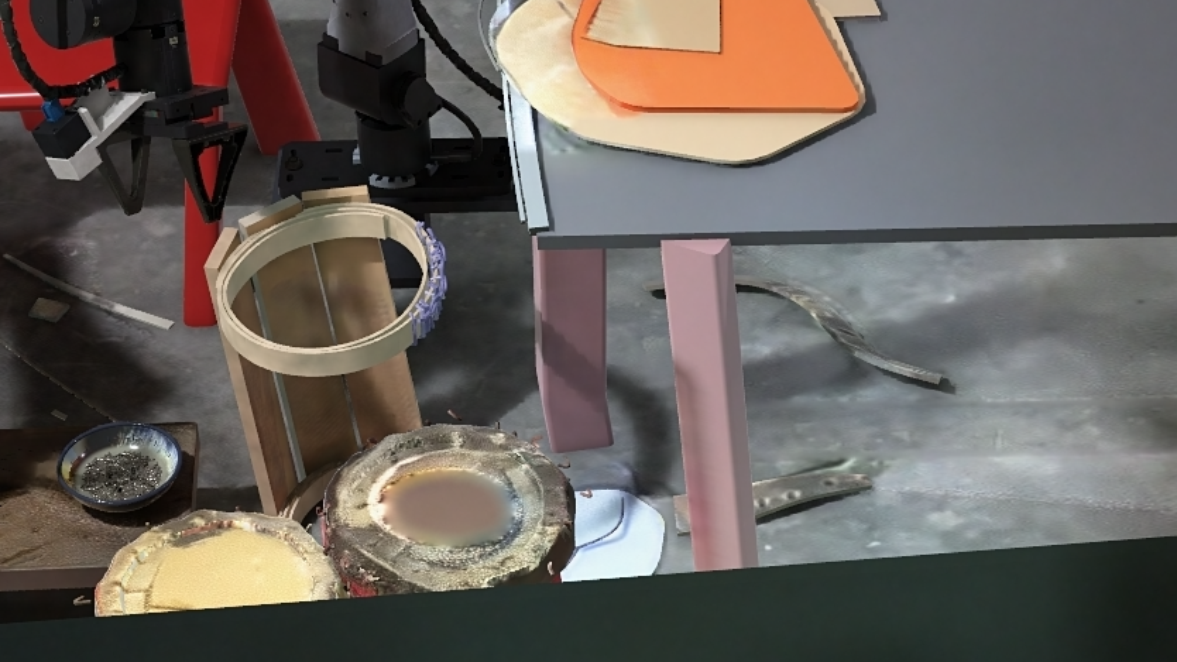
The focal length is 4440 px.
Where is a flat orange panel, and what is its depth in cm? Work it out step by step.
Position in the image: (754, 21)
Edge pixels: (572, 24), (819, 24)
Apparent span = 819 - 572 = 247 px
Actual span ≈ 17.7 cm
Distance = focal length * actual span / apparent span = 4440 * 17.7 / 247 = 318.2 cm
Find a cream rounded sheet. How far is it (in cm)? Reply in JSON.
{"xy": [538, 69], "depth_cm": 316.3}
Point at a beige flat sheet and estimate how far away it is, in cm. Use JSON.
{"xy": [630, 16], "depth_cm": 319.7}
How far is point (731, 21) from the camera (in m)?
3.193
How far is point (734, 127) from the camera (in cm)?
310.6
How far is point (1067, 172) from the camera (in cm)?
306.5
